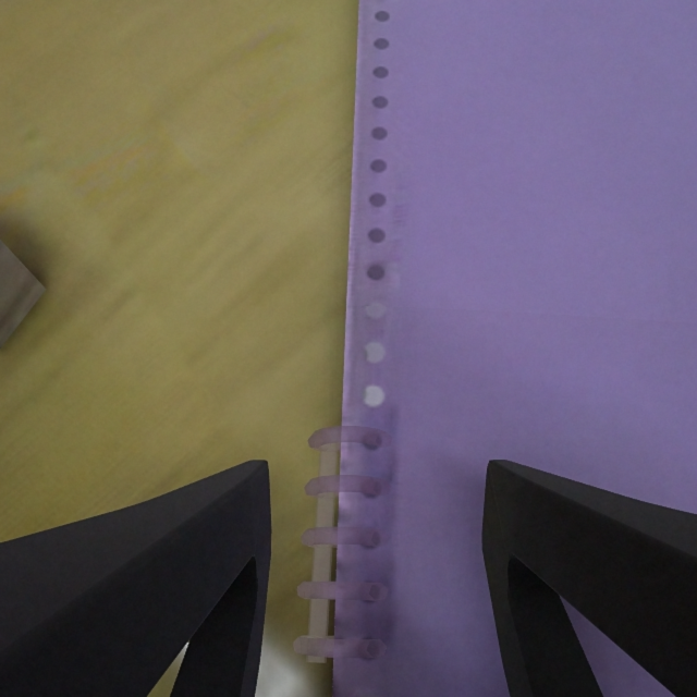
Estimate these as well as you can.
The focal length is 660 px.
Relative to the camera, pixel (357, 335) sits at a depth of 0.141 m.
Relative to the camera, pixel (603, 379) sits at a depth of 0.138 m.
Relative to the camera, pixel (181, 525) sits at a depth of 0.050 m.
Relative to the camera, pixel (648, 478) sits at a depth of 0.131 m.
